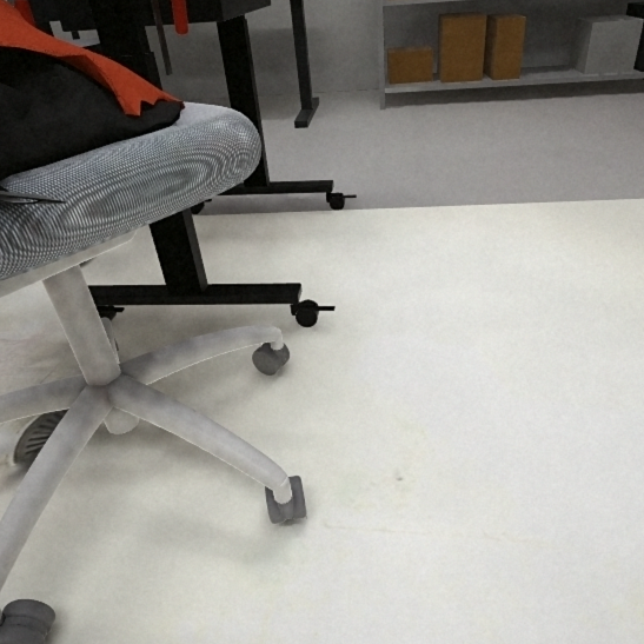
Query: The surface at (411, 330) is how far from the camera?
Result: It's about 1215mm away.
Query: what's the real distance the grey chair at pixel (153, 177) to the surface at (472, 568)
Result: I get 639mm.
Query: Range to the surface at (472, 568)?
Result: It's roughly 722mm from the lens.
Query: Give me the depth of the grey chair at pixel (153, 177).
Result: I'd estimate 555mm.
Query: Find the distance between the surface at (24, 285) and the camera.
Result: The surface at (24, 285) sits about 663mm away.
